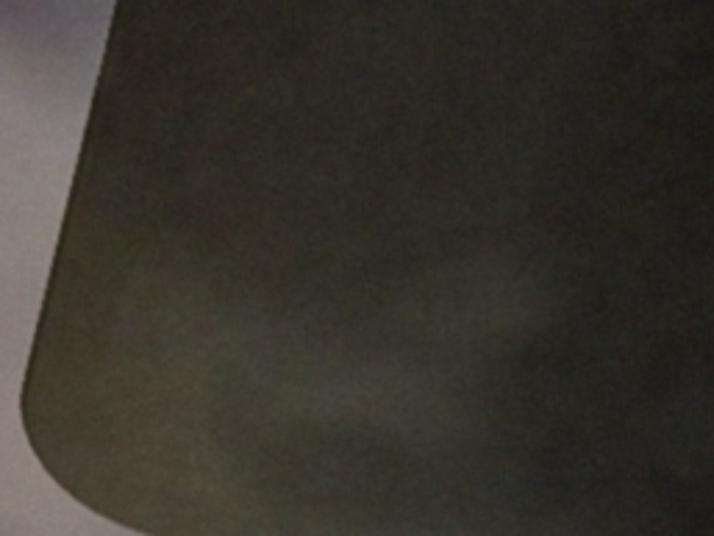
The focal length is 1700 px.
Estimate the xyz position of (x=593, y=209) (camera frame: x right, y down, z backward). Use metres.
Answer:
(0.031, -0.008, -0.223)

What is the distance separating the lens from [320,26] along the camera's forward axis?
0.696 ft

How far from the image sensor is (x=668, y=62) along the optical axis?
207 mm

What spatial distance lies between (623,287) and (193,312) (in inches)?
2.41

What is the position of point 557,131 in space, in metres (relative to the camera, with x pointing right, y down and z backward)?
(0.025, -0.017, -0.216)

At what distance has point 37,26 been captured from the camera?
176.8cm

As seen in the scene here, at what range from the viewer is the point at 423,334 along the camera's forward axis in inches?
9.53

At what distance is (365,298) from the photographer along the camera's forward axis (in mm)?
239

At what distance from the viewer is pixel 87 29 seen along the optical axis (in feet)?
5.753

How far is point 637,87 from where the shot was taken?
0.210 metres

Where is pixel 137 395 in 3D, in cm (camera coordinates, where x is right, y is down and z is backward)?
(-3.2, 1.9, -25.9)

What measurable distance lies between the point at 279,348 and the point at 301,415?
0.013 m

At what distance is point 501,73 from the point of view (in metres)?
0.212

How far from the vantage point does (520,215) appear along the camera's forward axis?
0.740ft
